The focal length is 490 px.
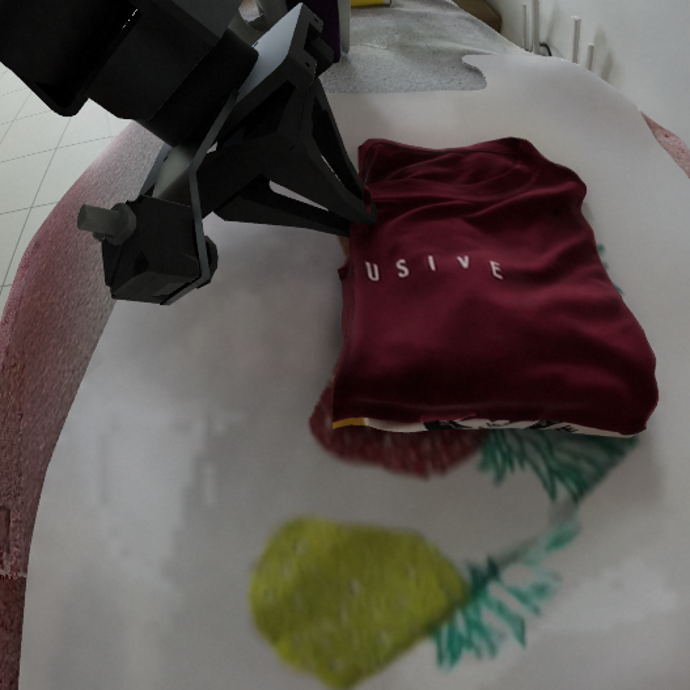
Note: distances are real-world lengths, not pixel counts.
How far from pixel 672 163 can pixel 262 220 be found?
370 mm

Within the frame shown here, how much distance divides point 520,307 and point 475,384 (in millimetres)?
41

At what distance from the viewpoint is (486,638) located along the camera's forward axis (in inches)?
6.85

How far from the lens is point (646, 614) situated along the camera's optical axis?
17.1 cm

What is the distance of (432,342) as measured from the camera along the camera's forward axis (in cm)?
18.9

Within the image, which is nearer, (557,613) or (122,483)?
(557,613)

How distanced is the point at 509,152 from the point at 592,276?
111mm

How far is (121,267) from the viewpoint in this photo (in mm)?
128

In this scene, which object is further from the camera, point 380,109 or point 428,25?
point 428,25

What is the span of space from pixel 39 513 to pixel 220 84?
214 mm

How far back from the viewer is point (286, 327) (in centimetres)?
24.6

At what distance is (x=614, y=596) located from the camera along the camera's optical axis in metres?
0.18

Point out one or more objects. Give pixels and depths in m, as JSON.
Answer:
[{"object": "folded maroon shirt", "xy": [528, 334], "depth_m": 0.196}]

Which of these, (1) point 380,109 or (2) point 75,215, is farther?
(1) point 380,109

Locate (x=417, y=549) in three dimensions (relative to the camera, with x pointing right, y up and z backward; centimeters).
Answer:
(3.2, -8.7, -19.6)

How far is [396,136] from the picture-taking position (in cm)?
34.2

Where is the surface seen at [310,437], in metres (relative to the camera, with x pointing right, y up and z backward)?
(-0.015, -0.043, -0.222)

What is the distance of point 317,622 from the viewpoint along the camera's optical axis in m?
0.18
